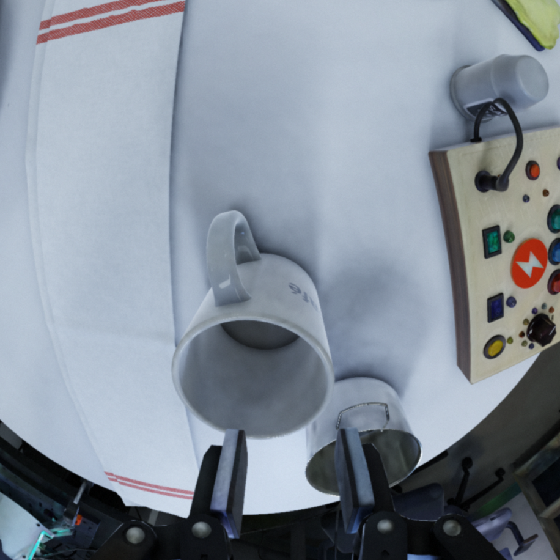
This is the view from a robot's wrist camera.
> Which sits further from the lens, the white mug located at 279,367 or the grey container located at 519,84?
The white mug.
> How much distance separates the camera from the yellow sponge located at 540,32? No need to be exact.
Around 0.14m.
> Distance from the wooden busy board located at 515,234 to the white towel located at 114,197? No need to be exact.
Around 0.30m.
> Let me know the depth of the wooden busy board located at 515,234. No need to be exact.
Around 0.19m.
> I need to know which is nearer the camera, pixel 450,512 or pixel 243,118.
Pixel 243,118.
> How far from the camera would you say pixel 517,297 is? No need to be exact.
Around 0.20m.
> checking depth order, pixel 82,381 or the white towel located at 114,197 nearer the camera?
The white towel located at 114,197.
